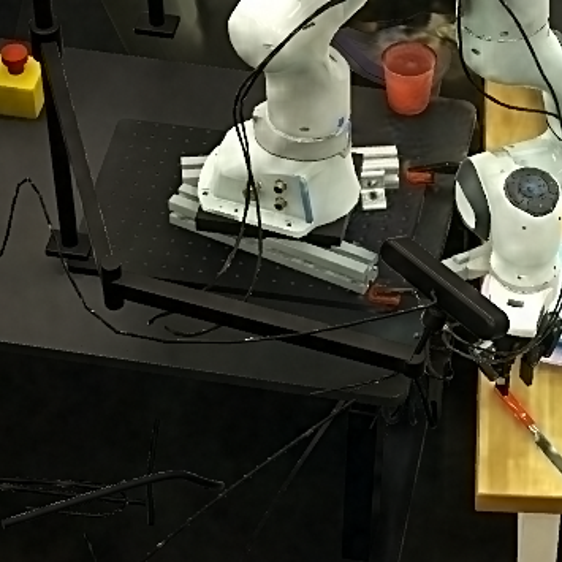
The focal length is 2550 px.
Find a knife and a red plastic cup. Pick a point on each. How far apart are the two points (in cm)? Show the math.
Knife: at (553, 456), depth ≈ 333.0 cm
Red plastic cup: at (404, 98), depth ≈ 366.8 cm
Offset in the image plane ≈ 55.3 cm
Depth offset = 366.8 − 333.0 = 33.8 cm
Straight-line distance = √(offset in the image plane² + depth offset²) = √(55.3² + 33.8²) = 64.8 cm
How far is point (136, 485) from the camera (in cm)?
339.8
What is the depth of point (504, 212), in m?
3.09
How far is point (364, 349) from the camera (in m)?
2.80
